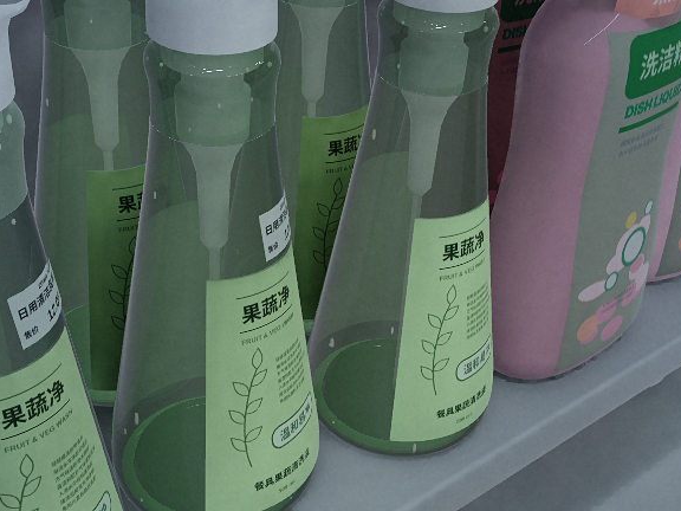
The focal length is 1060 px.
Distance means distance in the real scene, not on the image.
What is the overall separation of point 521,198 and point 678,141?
4.71 inches

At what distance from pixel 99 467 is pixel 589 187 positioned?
0.23 metres

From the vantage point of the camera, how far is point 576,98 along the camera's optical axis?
0.43m

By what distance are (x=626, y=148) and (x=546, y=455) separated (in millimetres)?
501

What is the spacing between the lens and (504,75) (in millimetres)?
522

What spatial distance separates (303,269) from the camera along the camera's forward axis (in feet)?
1.67

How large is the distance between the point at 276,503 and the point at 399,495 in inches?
2.29

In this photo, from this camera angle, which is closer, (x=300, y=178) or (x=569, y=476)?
(x=300, y=178)

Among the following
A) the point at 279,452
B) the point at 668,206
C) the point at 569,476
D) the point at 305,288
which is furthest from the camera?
the point at 569,476

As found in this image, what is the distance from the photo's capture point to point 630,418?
3.117 feet

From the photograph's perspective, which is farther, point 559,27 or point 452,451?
point 452,451

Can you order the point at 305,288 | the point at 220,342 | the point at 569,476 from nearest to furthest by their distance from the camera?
the point at 220,342 → the point at 305,288 → the point at 569,476

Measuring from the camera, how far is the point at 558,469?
0.89 m

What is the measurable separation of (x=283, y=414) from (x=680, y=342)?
0.25 meters

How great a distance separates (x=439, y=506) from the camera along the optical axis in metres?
0.46

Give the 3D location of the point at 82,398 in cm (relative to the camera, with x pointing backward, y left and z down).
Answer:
(-35.4, 8.6, 4.7)

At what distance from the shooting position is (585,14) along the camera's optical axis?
0.43 meters

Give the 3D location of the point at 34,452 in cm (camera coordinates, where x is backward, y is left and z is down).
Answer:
(-33.5, 9.7, 6.2)

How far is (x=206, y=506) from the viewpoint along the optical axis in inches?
16.02

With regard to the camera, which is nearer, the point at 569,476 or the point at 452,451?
the point at 452,451

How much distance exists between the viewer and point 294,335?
40.0cm

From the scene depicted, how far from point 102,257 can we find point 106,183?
33 millimetres

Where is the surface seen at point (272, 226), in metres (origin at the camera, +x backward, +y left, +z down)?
(-0.371, 0.024, -0.010)
